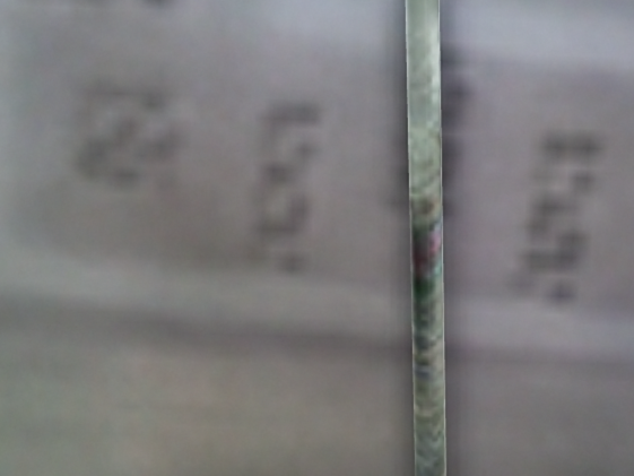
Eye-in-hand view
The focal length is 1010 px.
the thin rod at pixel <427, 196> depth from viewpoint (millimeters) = 143
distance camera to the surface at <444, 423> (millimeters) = 149
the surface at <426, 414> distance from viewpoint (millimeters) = 147
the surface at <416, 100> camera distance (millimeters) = 142
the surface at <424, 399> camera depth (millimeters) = 147
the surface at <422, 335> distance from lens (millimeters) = 146
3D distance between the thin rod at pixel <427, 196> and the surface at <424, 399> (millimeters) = 30
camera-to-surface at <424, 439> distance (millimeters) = 148
